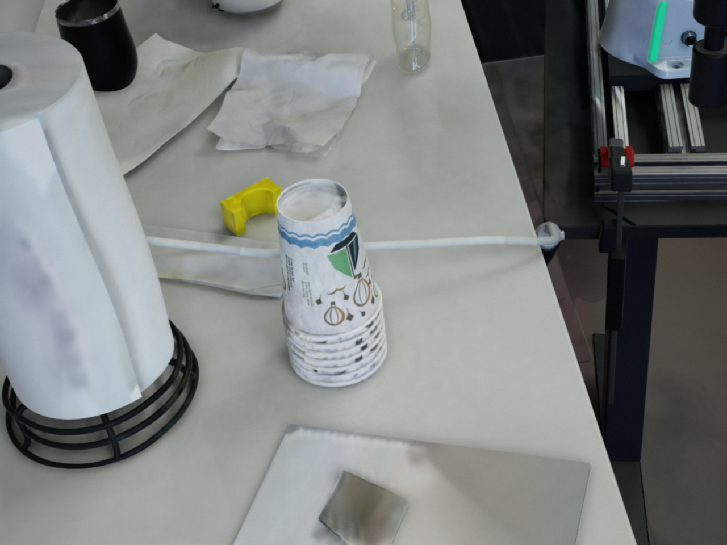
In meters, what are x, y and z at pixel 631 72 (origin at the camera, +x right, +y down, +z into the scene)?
(0.312, -0.232, 1.251)

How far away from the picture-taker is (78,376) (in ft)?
2.77

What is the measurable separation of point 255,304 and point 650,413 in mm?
1169

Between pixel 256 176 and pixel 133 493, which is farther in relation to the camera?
pixel 256 176

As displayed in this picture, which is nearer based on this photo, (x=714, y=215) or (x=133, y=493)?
(x=133, y=493)

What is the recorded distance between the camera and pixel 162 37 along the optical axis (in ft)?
4.87

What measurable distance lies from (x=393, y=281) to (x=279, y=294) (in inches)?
4.34

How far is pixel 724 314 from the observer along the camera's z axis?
216.4cm

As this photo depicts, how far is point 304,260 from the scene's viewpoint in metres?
0.86

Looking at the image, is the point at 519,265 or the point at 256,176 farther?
the point at 256,176

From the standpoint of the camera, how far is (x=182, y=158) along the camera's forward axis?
1246 mm

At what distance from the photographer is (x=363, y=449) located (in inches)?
34.52

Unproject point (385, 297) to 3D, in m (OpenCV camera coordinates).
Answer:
(0.021, 0.023, 1.023)

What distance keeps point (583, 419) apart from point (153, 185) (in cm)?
57.4

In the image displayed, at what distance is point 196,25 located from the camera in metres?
1.50

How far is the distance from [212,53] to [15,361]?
2.150 ft

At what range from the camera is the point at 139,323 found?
855 millimetres
